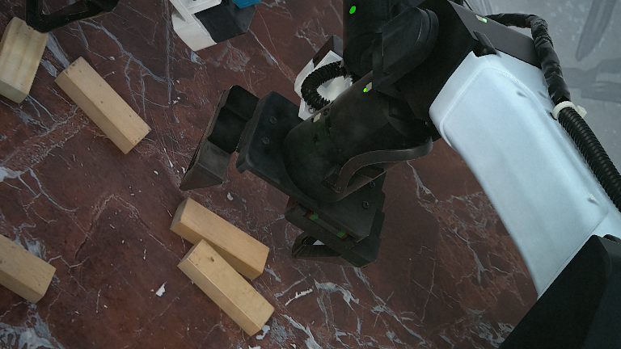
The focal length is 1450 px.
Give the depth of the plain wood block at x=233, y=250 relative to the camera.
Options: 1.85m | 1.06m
1.06m
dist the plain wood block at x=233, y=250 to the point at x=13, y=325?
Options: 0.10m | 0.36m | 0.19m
0.19m
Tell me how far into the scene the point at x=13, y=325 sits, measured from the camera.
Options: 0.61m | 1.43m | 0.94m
0.94m
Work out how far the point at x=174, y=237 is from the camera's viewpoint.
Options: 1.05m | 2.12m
1.05m
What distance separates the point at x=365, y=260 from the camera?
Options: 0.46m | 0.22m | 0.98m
0.98m
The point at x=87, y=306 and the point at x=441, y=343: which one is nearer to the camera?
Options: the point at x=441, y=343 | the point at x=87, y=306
the point at x=87, y=306
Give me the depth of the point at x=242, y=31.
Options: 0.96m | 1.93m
0.96m
